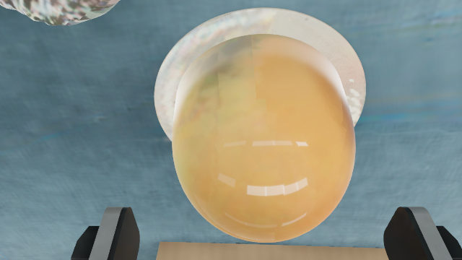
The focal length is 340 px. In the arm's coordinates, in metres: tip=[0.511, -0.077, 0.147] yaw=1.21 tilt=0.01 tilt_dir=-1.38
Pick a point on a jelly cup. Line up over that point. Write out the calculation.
Jelly cup: pixel (250, 112)
Where the gripper would land: (255, 116)
Error right in the image ≈ -0.004 m
Error up in the image ≈ 0.034 m
Image right, in the arm's axes = (cos(yaw), sin(yaw)) = (cos(1.21), sin(1.21)) = (0.353, 0.936)
Image up, in the arm's axes = (-sin(yaw), cos(yaw)) = (-0.936, 0.353)
Move = error right × image right + error up × image up = -0.004 × (0.353, 0.936) + 0.034 × (-0.936, 0.353) = (-0.033, 0.008) m
New position = tip + move = (0.511, -0.077) + (-0.033, 0.008) = (0.478, -0.069) m
Length of the move = √((-0.033)² + 0.008²) = 0.034 m
Lined up before the move (within 0.02 m)? 0.034 ≥ 0.02, so no
